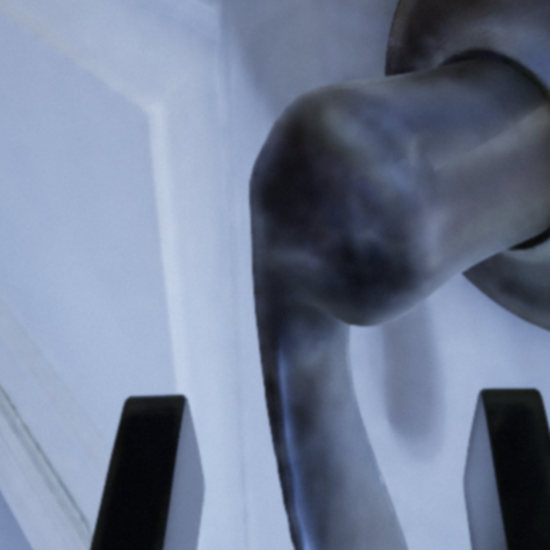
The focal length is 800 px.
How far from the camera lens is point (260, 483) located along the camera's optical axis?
260 millimetres

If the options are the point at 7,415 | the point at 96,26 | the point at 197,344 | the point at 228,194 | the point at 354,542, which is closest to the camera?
the point at 354,542

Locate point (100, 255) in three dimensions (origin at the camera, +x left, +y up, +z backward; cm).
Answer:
(6.8, 0.8, -31.7)

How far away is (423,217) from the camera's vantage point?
80mm

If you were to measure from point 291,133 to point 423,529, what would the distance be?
0.420ft

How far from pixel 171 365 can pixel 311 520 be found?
0.591 ft

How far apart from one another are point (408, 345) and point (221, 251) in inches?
3.71

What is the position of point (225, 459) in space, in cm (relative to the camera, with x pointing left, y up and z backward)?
(1.8, -6.8, -30.4)

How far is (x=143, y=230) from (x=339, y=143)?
0.194 m

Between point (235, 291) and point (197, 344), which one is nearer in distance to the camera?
point (235, 291)

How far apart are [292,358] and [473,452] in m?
0.027

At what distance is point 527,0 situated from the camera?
98mm

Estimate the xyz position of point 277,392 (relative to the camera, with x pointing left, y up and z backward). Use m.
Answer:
(0.000, -0.016, -0.113)

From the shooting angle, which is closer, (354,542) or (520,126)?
(520,126)

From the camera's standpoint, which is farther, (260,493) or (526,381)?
(260,493)

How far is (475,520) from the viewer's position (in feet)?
0.324

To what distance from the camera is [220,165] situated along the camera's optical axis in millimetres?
227

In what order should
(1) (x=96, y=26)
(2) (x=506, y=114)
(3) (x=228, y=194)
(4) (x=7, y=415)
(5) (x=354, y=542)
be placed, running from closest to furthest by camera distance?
(2) (x=506, y=114), (5) (x=354, y=542), (3) (x=228, y=194), (1) (x=96, y=26), (4) (x=7, y=415)

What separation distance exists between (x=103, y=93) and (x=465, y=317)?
0.513ft

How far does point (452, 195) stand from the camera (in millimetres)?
82

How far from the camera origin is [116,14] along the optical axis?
0.247 meters

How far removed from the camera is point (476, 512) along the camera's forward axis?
9.8 centimetres

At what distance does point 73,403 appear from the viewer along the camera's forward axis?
1.571 feet
